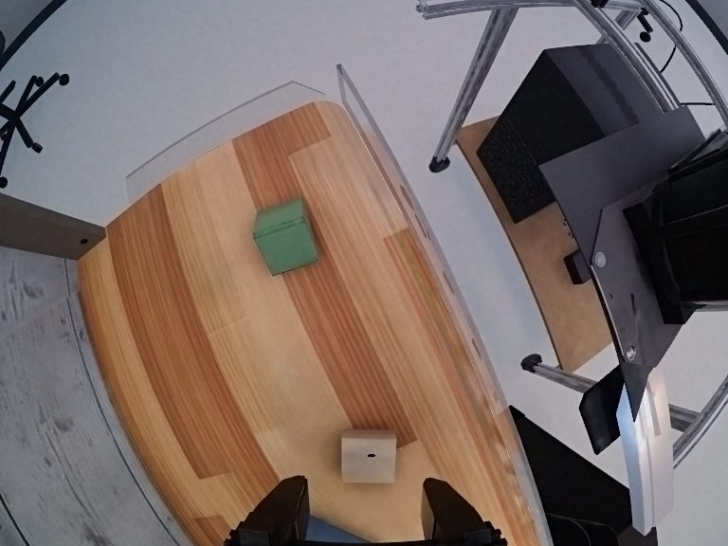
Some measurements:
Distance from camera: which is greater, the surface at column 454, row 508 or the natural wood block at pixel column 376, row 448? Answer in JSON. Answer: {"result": "natural wood block at pixel column 376, row 448"}
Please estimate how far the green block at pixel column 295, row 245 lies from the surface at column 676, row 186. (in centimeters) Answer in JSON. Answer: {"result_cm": 23.2}
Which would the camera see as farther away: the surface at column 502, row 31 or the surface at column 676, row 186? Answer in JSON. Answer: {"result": "surface at column 502, row 31"}
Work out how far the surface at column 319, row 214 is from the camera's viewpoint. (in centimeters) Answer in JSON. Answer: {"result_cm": 18.0}
